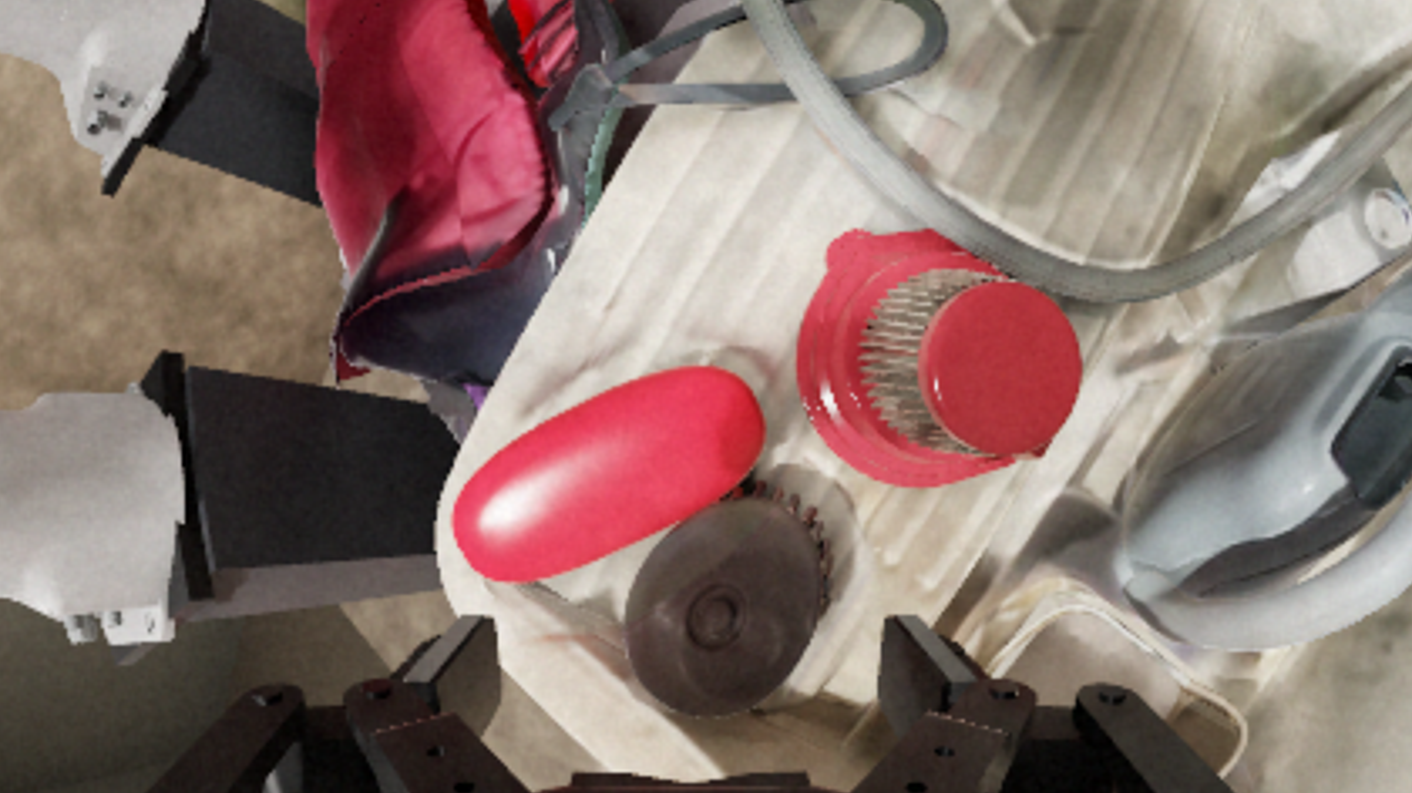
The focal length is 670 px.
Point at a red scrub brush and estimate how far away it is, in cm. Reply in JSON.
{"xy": [684, 435], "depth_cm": 23.1}
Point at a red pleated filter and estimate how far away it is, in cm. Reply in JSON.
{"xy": [959, 330], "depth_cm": 15.5}
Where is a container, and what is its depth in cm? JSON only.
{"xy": [1211, 727], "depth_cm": 30.5}
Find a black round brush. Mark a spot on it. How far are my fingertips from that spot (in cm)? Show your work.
Where the fingertips would meet: at (689, 649), depth ≈ 14.8 cm
Black round brush: at (694, 606), depth ≈ 24.0 cm
Forward = object depth - fingertip depth = 24.0 - 14.8 = 9.2 cm
Right of the fingertips ≈ 0.2 cm
Down from the fingertips ≈ 0.7 cm
Total distance = sqrt(forward^2 + right^2 + down^2) = sqrt(9.2^2 + 0.2^2 + 0.7^2) = 9.2 cm
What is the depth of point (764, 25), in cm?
19.7
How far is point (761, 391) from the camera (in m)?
0.262
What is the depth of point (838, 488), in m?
0.267
